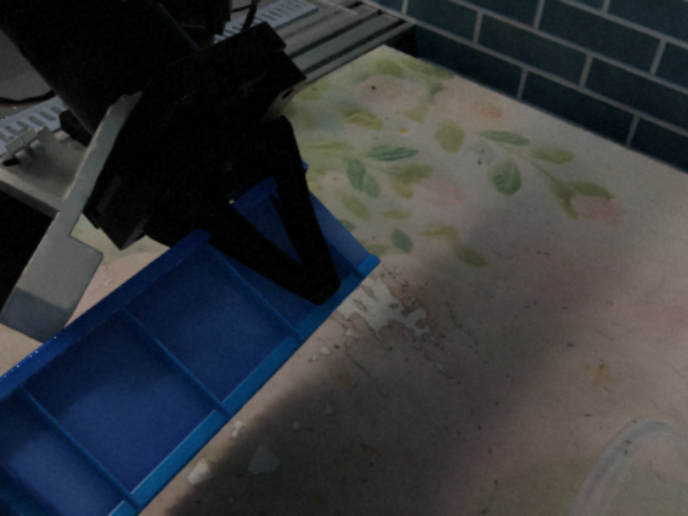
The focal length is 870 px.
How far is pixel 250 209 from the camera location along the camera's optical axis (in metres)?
0.372

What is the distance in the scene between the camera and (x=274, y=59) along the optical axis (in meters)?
0.350

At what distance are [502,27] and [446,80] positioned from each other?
8.8cm

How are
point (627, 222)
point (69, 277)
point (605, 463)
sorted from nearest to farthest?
point (69, 277) < point (605, 463) < point (627, 222)

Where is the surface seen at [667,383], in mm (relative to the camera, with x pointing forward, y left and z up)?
(570, -214, -83)

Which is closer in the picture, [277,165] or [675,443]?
[277,165]

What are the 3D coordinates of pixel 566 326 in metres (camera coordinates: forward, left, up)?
(0.604, -0.155, -0.048)

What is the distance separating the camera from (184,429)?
12.08 inches

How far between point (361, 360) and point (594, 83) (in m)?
0.444

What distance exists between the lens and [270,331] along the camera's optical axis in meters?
0.345

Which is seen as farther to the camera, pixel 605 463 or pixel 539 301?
pixel 539 301

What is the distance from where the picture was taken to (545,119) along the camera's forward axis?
2.700ft

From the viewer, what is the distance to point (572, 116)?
0.887 m

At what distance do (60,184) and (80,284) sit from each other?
0.048 m

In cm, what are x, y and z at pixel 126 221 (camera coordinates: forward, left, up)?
(36.2, 8.9, 1.5)

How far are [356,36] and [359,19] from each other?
0.144 ft

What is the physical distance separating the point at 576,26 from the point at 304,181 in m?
0.557

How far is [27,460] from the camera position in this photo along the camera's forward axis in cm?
27.6

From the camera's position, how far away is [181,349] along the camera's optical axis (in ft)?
1.059

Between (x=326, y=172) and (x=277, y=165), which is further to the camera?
(x=326, y=172)

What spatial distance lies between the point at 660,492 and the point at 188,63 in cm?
36.6

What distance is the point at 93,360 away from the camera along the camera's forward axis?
304 millimetres

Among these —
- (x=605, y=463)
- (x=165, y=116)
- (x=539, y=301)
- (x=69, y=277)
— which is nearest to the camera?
(x=69, y=277)
